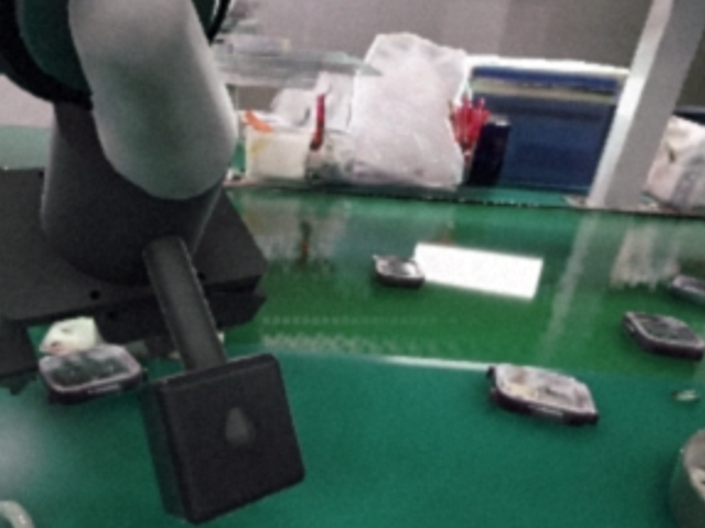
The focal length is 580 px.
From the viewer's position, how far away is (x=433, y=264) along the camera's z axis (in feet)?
1.728

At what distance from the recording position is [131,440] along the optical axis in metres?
0.237

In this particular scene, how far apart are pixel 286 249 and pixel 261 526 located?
32.8 cm

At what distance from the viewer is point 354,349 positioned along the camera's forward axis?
0.356 meters

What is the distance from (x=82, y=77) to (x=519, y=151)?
802mm

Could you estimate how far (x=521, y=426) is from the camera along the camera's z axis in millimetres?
304

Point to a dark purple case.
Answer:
(82,379)

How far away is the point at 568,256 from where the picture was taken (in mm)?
596

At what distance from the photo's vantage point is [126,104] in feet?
0.389

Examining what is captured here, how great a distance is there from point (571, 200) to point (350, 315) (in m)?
0.496

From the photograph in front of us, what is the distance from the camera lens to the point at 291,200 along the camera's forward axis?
678 millimetres

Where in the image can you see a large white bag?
(423, 87)

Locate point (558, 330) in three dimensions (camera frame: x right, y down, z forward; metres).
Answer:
(0.130, 0.048, 0.429)

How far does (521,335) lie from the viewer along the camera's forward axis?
16.23 inches

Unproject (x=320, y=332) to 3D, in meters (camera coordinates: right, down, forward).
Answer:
(-0.024, 0.045, 0.371)
